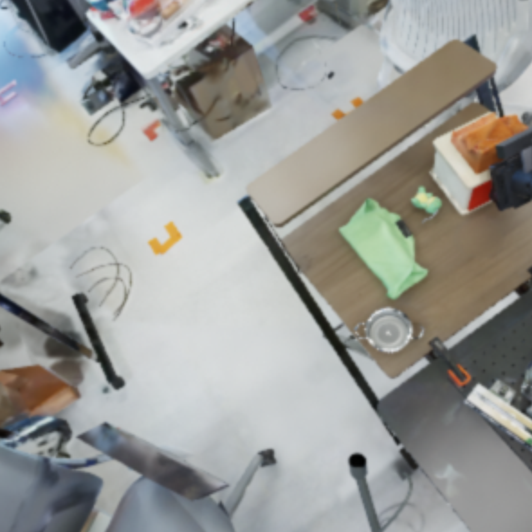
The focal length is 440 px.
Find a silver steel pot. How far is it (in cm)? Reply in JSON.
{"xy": [397, 329], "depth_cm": 97.4}
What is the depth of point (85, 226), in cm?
224.1
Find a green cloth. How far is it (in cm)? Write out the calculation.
Pixel: (365, 231)
Endpoints: (364, 261), (407, 229)
Apparent span = sqrt((407 - 364)**2 + (261 - 229)**2) = 54 px
Real span ~ 13.0 cm
Depth = focal length * real span / apparent span = 440 * 13.0 / 54 = 105.9 cm
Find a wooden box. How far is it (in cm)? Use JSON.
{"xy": [466, 195], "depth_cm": 97.7}
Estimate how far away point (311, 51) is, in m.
2.333
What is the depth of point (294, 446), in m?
1.629
